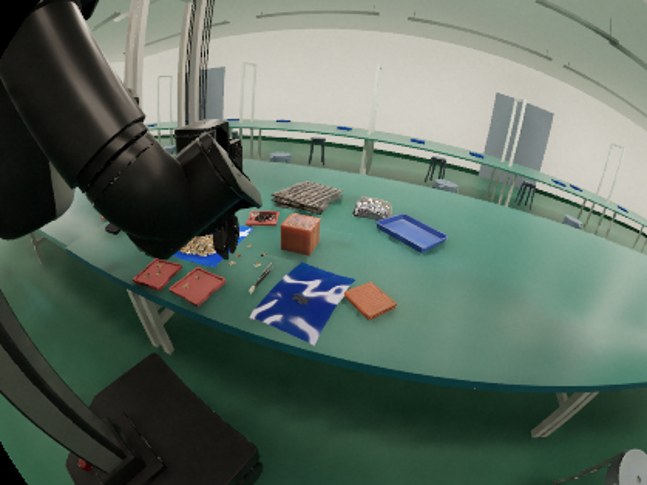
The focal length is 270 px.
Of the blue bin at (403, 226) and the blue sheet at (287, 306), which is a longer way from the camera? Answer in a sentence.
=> The blue bin is the more distant one.
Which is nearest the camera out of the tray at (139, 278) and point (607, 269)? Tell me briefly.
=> Should be the tray at (139, 278).
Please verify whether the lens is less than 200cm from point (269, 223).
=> Yes.
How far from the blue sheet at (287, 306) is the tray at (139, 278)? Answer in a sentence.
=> That's roughly 39cm.
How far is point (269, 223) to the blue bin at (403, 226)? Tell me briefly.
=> roughly 46cm
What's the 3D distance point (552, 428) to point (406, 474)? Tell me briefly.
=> roughly 74cm
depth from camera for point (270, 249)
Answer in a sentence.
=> The depth is 75cm.
